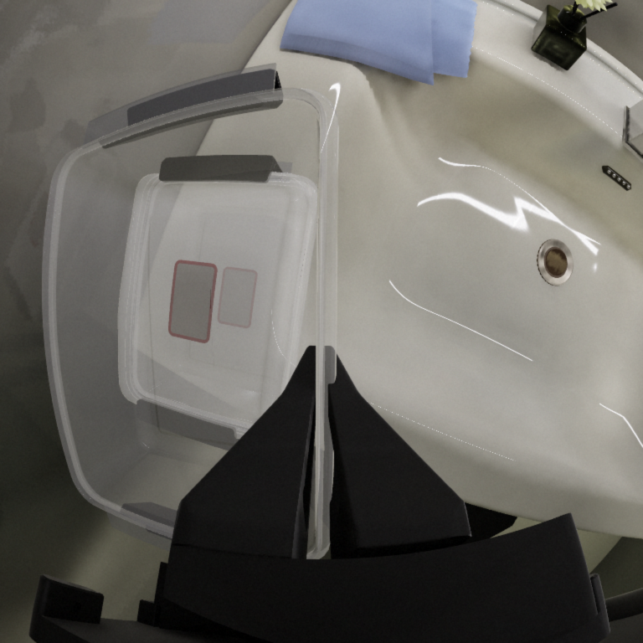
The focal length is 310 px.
Q: I want to know the distance between the gripper fingertips and the black diffuser bottle seen at x=541, y=42. Tell me briefly.
A: The black diffuser bottle seen at x=541, y=42 is located 0.340 m from the end effector's fingertips.
